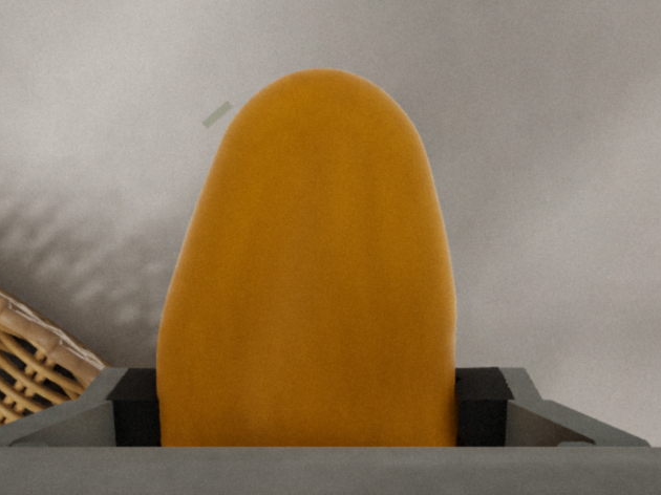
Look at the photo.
Input: fingers to the brown wicker basket located at <63, 347> how far
[centimeters] Leave out the unit.
Output: 6.9
